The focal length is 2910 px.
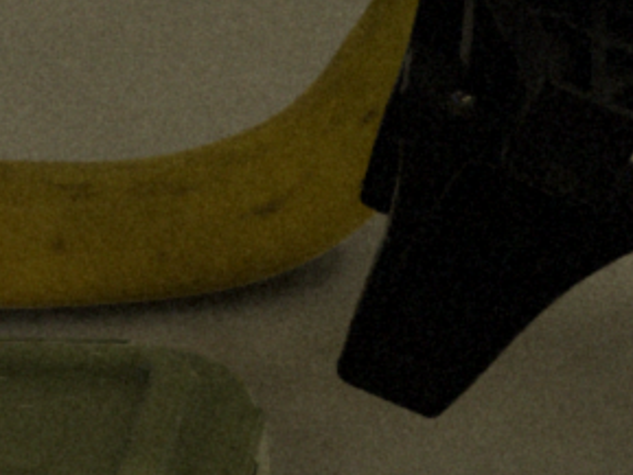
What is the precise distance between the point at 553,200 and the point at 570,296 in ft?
0.705

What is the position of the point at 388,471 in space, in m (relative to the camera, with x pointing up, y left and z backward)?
(-0.055, -0.017, -0.683)

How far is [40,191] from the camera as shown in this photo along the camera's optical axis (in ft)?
2.464

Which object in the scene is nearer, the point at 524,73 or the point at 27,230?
the point at 524,73

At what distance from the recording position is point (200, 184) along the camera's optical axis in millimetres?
753

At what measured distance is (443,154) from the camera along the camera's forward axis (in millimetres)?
532

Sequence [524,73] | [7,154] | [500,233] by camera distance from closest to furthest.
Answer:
[524,73], [500,233], [7,154]

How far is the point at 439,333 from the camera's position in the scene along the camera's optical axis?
22.33 inches

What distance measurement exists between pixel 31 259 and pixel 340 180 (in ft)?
0.270

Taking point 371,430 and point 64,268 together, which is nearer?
point 371,430

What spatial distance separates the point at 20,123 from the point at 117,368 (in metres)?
0.291

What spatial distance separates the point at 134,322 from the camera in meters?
0.756

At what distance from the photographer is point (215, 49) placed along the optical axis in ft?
3.056

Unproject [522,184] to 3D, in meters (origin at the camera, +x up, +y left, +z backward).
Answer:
(0.010, -0.039, -0.551)

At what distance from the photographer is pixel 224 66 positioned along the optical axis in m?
0.918

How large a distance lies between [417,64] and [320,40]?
0.399 meters

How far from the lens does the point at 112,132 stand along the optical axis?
0.873 m

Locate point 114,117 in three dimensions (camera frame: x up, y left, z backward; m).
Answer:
(0.037, 0.061, -0.884)

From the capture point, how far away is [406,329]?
1.861ft

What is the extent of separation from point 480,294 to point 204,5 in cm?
42.1

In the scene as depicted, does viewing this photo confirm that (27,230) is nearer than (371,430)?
No

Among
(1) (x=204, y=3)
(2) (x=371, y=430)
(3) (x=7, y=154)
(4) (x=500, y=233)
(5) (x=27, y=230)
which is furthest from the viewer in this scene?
(1) (x=204, y=3)

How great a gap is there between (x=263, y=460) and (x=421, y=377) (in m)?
0.040
